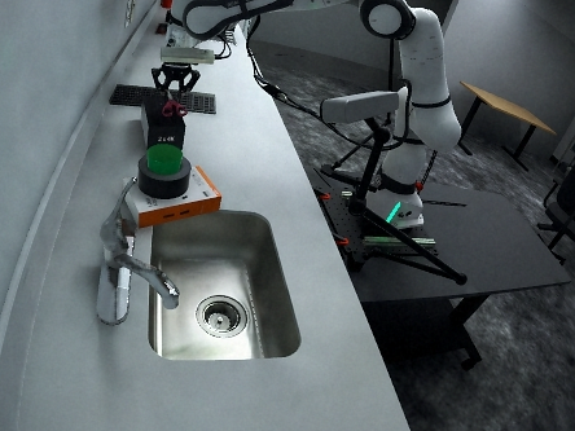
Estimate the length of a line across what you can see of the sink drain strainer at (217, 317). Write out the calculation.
Real size ≈ 8.0 cm
Edge pixels: (203, 317), (237, 317)
Apparent size = 237 - 203 = 34 px
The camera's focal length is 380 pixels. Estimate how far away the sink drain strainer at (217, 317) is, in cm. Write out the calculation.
Distance = focal length * real size / apparent size = 380 * 8.0 / 34 = 89.4 cm
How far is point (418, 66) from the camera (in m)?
0.792
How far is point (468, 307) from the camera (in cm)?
176.5
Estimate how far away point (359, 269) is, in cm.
98.4
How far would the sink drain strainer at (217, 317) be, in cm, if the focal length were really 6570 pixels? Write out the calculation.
Distance = focal length * real size / apparent size = 6570 * 8.0 / 34 = 1545.9 cm
